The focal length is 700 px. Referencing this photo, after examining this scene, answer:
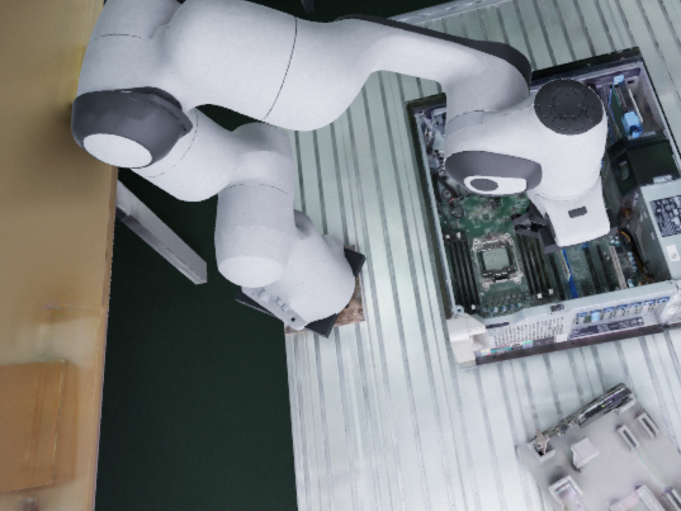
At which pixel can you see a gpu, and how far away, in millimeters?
(611, 400), 1066 millimeters

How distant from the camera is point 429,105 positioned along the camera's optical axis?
125.5 centimetres

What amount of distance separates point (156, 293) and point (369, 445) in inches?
55.38

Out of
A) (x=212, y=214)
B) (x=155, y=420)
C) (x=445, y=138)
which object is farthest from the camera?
(x=212, y=214)

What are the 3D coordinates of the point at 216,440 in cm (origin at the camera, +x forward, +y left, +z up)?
(216.8, 37.8, -56.3)

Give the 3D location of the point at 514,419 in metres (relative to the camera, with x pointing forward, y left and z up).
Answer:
(1.173, -0.290, -0.272)

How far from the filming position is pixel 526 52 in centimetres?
146.0

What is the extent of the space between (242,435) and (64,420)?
30.17 inches

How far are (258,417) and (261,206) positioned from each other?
4.337ft

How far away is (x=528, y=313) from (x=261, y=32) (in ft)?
2.02

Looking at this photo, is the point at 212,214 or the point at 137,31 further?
the point at 212,214

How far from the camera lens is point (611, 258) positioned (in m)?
1.21

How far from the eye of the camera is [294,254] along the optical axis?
41.40 inches

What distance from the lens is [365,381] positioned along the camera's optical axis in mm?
1275

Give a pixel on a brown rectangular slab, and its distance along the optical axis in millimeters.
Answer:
[10, 433], 1482 millimeters

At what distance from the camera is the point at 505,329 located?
1093mm

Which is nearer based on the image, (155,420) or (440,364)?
(440,364)

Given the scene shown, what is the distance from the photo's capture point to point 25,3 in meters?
2.04

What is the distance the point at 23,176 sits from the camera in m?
1.77
